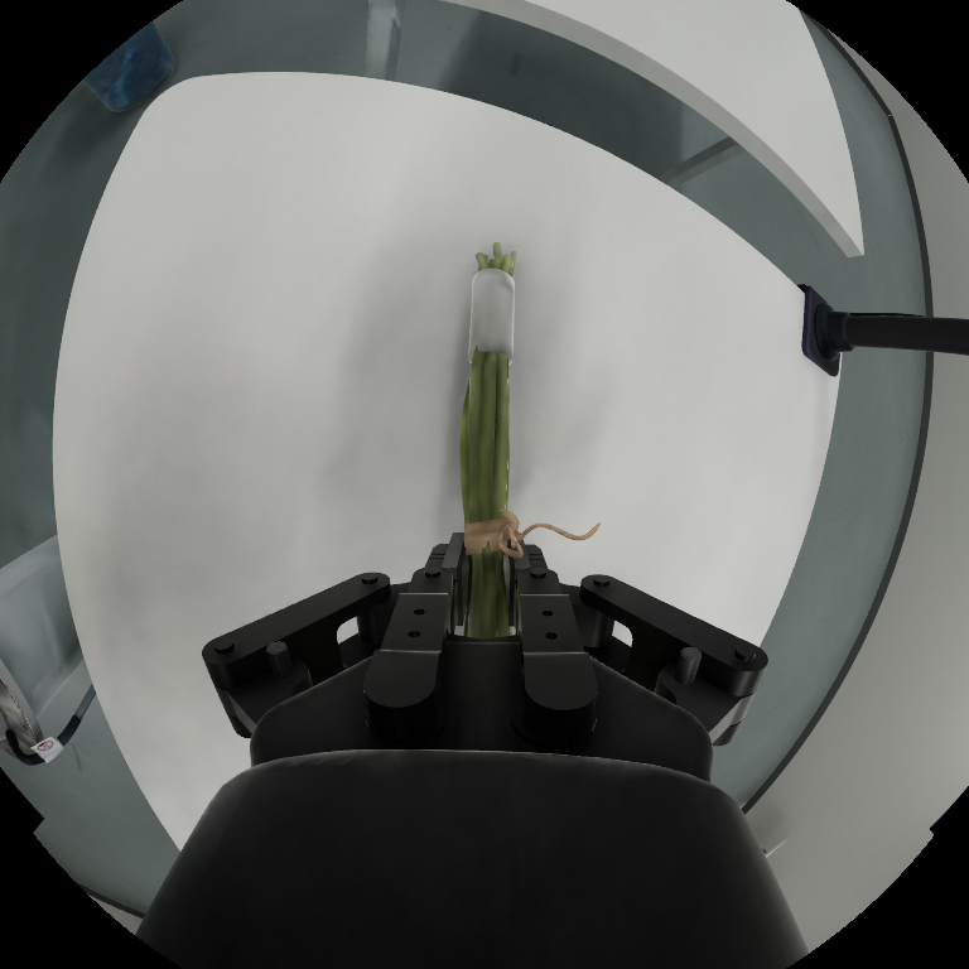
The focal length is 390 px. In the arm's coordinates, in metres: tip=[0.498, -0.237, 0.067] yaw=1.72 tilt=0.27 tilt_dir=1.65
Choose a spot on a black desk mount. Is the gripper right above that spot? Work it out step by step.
Black desk mount: pixel (819, 338)
Where the gripper would land: (461, 520)
Error right in the image ≈ 0.308 m
Error up in the image ≈ 0.132 m
Image right, in the arm's axes = (cos(yaw), sin(yaw)) = (cos(1.72), sin(1.72)) = (-0.149, 0.989)
Image up, in the arm's axes = (-sin(yaw), cos(yaw)) = (-0.989, -0.149)
Move = error right × image right + error up × image up = 0.308 × (-0.149, 0.989) + 0.132 × (-0.989, -0.149) = (-0.176, 0.285) m
Target = tip + move = (0.498, -0.237) + (-0.176, 0.285) = (0.322, 0.048) m
Distance to move = √((-0.176)² + 0.285²) = 0.335 m
Lined up (within 0.02 m)? 0.335 ≥ 0.02, so no
